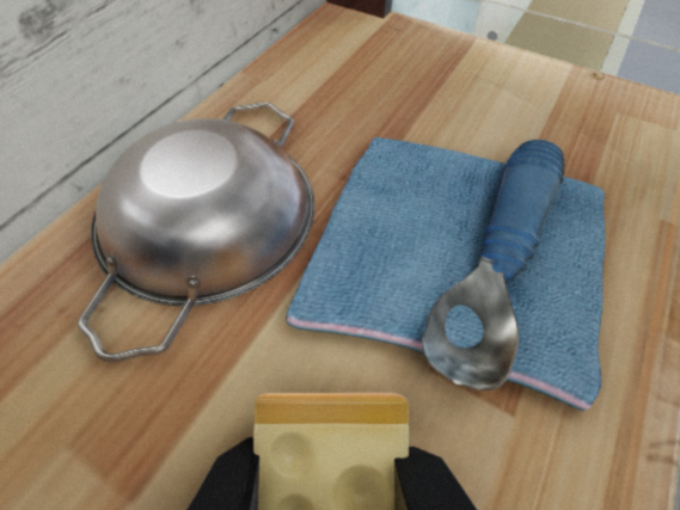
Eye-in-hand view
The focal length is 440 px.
Tell me how far into the scene point (381, 338) sits, measured from the camera. Round it.
0.16 meters

Point (176, 184) to point (433, 475), how far? Round it.
0.13 meters

Which object, point (433, 475) or point (176, 184), has more distance to the camera?
Point (176, 184)

Depth to the spoon at (485, 296), please. Round it.
0.16 meters

What is the depth value of the silver metal bowl at (187, 239)? Round it.
0.16 meters

So how far away from us is point (464, 257) in this picture? Round it.
0.17 meters

Let me know the depth of point (485, 184). Round it.
0.20 meters

Can you tell how far point (490, 198) is from the camera? Round it.
0.19 meters

